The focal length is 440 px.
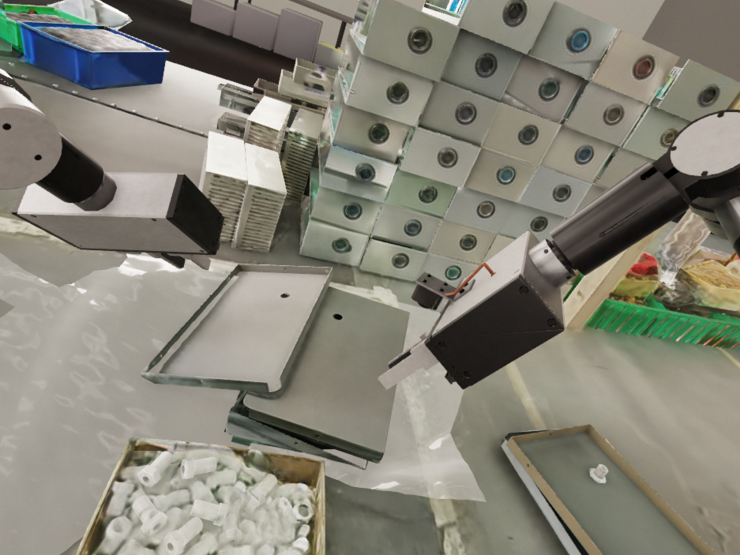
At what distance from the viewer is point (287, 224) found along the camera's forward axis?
82.4cm

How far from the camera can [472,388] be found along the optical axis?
2.031 ft

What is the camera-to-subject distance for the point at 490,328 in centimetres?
28.7

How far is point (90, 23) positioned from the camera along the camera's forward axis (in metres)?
1.218

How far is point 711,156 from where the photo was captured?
0.887 feet

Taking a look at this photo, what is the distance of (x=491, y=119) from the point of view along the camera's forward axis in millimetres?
630

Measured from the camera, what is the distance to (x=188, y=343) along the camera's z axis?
0.506 metres

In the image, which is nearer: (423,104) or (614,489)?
(614,489)

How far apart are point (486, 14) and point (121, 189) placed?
467 mm

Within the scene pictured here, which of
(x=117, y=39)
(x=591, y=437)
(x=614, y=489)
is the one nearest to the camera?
(x=614, y=489)

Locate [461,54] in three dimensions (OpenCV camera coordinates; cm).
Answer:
(12.3, -29.9, 58.0)

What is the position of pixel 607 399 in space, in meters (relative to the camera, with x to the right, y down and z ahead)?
(0.383, 0.197, 0.704)

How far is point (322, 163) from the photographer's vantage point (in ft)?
2.462

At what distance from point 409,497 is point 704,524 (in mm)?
406

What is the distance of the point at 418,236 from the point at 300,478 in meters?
0.453

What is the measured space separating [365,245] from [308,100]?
462 millimetres

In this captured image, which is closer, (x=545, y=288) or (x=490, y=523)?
(x=545, y=288)

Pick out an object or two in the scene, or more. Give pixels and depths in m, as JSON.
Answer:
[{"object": "gray panel", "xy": [243, 343], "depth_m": 0.504}, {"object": "fastener box", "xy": [310, 473], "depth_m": 0.407}]
